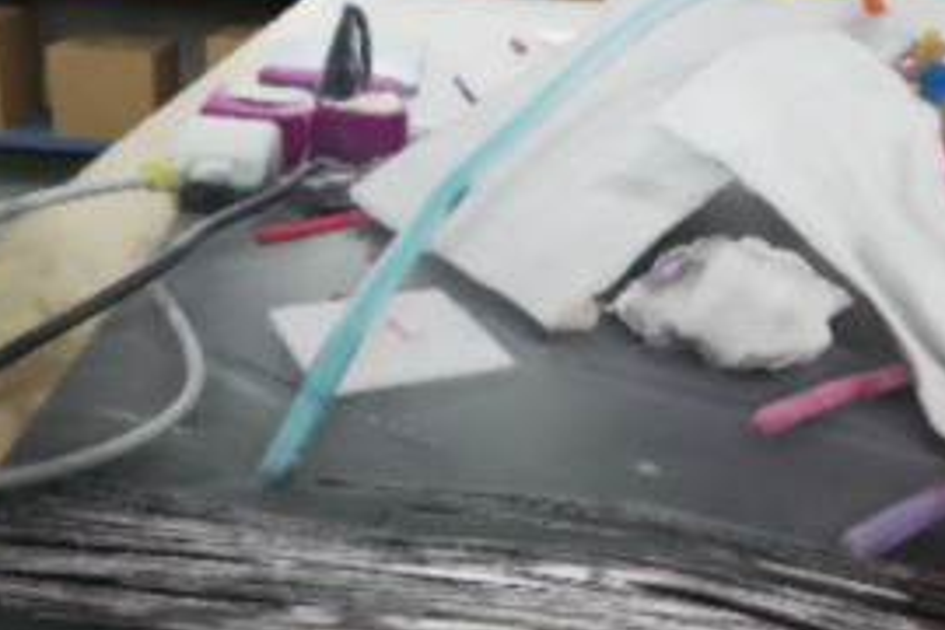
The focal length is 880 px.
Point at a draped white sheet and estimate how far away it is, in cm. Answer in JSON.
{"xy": [848, 152], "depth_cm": 27.5}
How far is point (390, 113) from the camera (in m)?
0.404
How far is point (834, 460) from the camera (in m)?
0.221
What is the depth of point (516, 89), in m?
0.357
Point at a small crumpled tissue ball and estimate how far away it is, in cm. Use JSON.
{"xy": [733, 302], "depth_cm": 25.6}
